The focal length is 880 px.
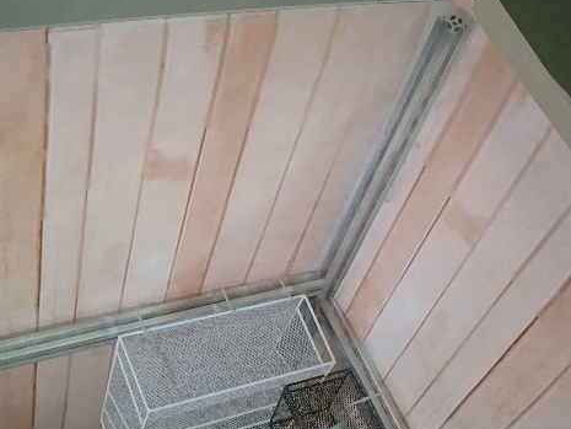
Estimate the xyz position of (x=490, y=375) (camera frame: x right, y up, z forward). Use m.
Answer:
(0.260, -0.204, 1.127)

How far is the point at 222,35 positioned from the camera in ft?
3.06

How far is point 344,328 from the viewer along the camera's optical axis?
4.569ft

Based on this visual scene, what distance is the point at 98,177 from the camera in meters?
1.02

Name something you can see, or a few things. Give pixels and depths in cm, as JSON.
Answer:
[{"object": "white wire rack", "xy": [200, 398], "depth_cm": 119.7}]

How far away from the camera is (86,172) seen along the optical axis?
1007mm

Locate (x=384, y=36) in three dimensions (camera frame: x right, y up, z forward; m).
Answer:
(0.114, 0.204, 1.027)

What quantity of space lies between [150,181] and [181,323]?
274 mm

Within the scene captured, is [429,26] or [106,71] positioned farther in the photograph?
[429,26]

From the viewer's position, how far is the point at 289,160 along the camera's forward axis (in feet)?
3.73

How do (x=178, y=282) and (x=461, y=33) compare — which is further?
(x=178, y=282)

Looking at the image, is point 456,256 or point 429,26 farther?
point 456,256

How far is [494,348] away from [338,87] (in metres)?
0.38

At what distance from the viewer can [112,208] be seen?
107.6 cm

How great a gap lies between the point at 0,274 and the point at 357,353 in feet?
1.84

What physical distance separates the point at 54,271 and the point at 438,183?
0.51 m

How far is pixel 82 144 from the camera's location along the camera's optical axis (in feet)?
3.18

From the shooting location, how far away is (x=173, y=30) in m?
0.90
